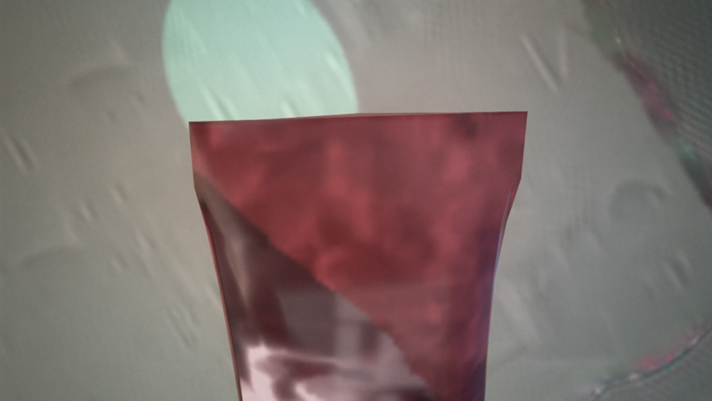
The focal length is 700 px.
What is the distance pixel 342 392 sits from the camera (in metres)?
0.088

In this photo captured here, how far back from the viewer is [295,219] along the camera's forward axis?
0.261 ft

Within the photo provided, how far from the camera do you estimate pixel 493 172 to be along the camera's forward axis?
0.081 meters

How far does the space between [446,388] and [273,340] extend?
23 millimetres

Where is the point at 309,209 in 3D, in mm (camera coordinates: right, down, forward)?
(-5, 1, 80)

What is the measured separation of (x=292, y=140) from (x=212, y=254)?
17mm

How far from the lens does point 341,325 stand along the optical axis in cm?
8.4

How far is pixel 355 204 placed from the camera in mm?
81

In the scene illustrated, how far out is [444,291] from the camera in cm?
8.3

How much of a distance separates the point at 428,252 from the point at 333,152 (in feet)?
0.053

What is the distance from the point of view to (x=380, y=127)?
7.9 centimetres

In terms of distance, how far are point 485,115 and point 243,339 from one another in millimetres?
39

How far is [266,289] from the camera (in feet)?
0.267

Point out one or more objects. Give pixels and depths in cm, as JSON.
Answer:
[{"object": "wafer packet", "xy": [373, 290], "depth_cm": 8.3}]

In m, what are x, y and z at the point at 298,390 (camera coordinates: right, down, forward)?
(-0.007, 0.024, 0.088)
